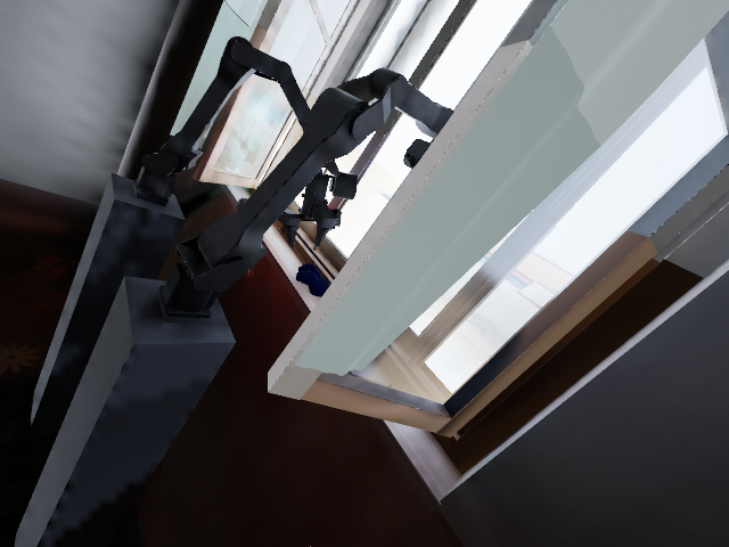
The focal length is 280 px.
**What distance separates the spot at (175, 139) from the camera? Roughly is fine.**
roughly 0.57 m

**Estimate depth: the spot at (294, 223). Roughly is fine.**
roughly 0.69 m

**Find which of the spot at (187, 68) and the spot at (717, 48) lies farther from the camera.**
the spot at (187, 68)

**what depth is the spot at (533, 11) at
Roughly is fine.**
roughly 0.24 m

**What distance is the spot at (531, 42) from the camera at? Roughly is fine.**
roughly 0.24 m

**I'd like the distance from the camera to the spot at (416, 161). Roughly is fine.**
roughly 0.69 m

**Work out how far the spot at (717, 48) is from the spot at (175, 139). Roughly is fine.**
roughly 0.81 m

